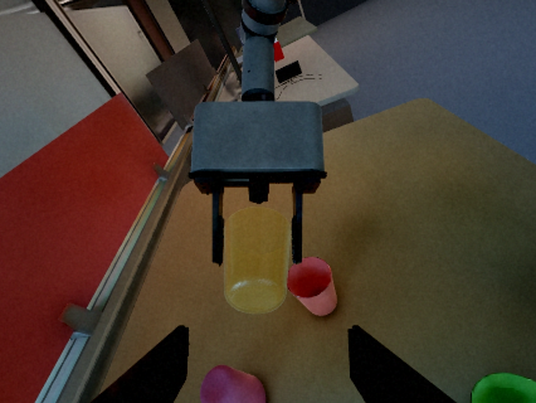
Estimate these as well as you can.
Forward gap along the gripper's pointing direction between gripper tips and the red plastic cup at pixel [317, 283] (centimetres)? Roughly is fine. Around 34 centimeters.
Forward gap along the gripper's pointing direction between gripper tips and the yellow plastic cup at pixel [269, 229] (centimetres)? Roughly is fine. Around 10 centimeters.
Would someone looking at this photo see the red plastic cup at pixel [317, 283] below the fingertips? No.
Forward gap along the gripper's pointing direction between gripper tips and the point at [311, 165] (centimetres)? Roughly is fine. Around 12 centimeters.
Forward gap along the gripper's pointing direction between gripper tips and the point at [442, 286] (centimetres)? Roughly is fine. Around 27 centimeters.
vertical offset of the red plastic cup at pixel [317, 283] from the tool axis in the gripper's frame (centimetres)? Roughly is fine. Down: 2 centimeters.
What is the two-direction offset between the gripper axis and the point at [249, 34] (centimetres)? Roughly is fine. Left: 2 centimeters, then up: 33 centimeters.
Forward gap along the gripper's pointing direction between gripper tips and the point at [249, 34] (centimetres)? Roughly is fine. Around 16 centimeters.
